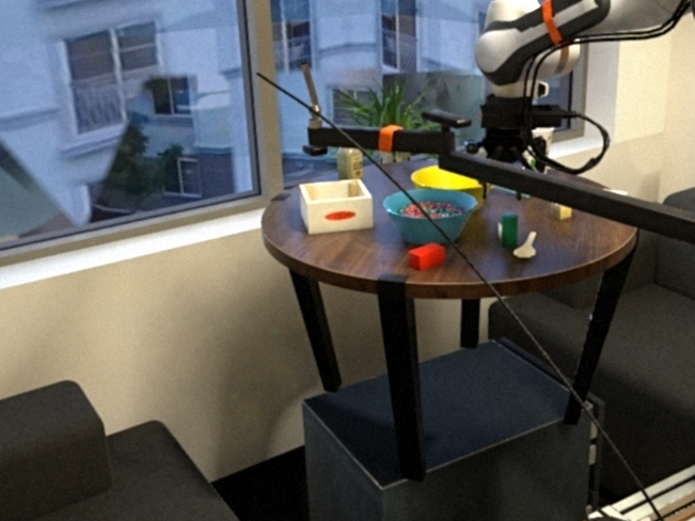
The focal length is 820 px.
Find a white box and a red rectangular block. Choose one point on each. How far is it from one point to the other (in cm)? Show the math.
White box: at (351, 210), depth ≈ 161.0 cm
Red rectangular block: at (436, 255), depth ≈ 143.5 cm
Gap in the image plane ≈ 17.4 cm
Depth gap = 161.0 − 143.5 = 17.5 cm
Total distance = √(gap in the image plane² + depth gap²) = √(17.4² + 17.5²) = 24.7 cm
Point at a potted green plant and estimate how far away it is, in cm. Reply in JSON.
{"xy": [385, 114], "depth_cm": 233.9}
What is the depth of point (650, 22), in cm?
113.2
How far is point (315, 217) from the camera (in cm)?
159.8
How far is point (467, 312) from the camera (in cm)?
210.9
